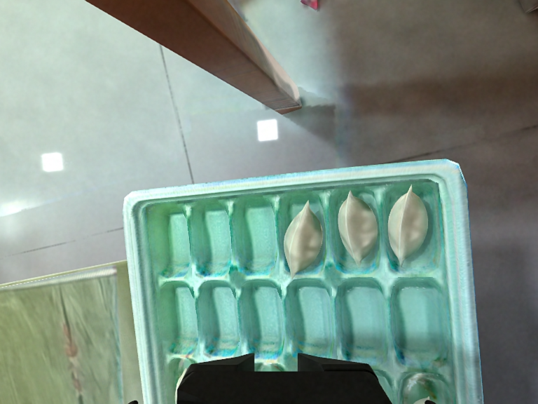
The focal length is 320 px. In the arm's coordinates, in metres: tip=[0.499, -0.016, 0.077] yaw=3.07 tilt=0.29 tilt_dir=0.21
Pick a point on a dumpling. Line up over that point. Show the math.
Dumpling: pixel (360, 226)
Going straight down, the gripper lands at: (294, 323)
Gap right in the image: about 0.047 m
Gap up in the image: about 0.079 m
Image right, in the arm's axes = (cos(yaw), sin(yaw)) = (cos(3.07), sin(3.07)) = (-0.997, 0.072)
Image up, in the arm's axes = (-sin(yaw), cos(yaw)) = (-0.072, -0.997)
Move = gap right * image right + gap up * image up = 0.047 * (-0.997, 0.072) + 0.079 * (-0.072, -0.997) = (-0.053, -0.075) m
New position = tip + move = (0.499, -0.016) + (-0.053, -0.075) = (0.446, -0.091) m
Distance to move = sqrt((-0.053)^2 + (-0.075)^2) = 0.092 m
Lined up before moving (within 0.02 m)? 0.092 >= 0.02, so no
